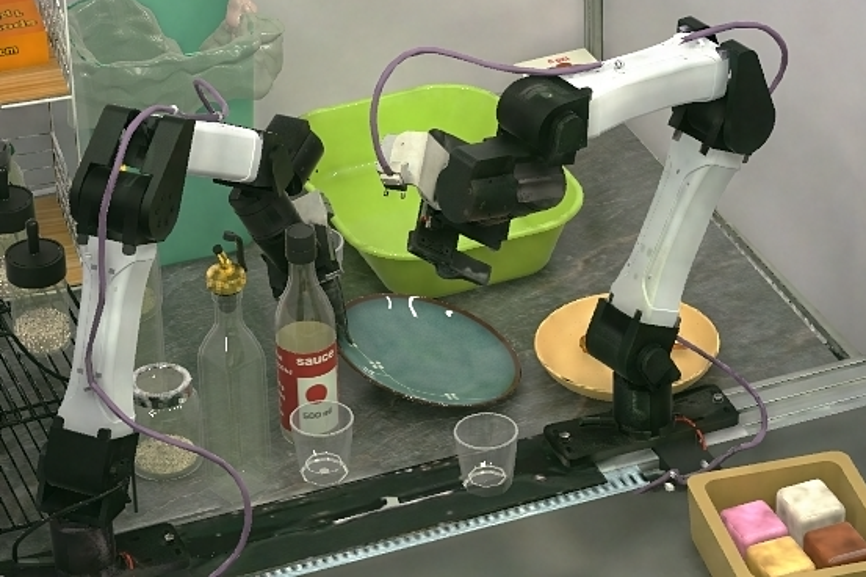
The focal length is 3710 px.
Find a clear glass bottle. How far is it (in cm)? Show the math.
Position in the image: (227, 408)
Edge pixels: (200, 397), (267, 393)
Size in the image = sqrt((267 - 200)**2 + (397 - 393)**2) = 67 px
Real size ~ 6.8 cm
Distance = focal length * real size / size in the image = 3710 * 6.8 / 67 = 376.5 cm
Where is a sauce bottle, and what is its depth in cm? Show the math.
Position in the image: (315, 348)
Edge pixels: (275, 353), (336, 350)
Size in the image = sqrt((336 - 275)**2 + (353 - 350)**2) = 61 px
Real size ~ 6.3 cm
Distance = focal length * real size / size in the image = 3710 * 6.3 / 61 = 383.2 cm
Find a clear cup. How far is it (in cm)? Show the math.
Position in the image: (329, 422)
Edge pixels: (321, 400), (321, 485)
Size in the image = 485 - 400 = 85 px
Real size ~ 8.9 cm
Distance = focal length * real size / size in the image = 3710 * 8.9 / 85 = 388.5 cm
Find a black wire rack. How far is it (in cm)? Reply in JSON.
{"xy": [41, 367], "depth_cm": 366.5}
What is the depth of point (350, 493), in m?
3.815
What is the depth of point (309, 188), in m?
4.191
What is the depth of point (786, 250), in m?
4.201
